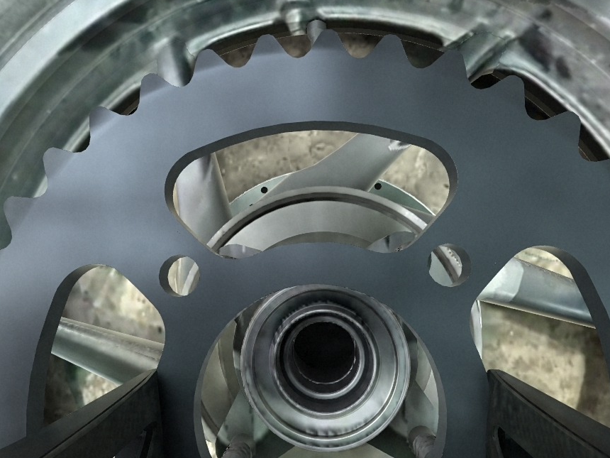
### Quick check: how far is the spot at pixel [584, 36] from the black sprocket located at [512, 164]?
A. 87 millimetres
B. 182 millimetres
B

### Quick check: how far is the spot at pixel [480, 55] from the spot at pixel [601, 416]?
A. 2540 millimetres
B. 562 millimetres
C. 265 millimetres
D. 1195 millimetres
C

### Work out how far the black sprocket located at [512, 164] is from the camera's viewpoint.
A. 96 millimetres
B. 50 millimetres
A

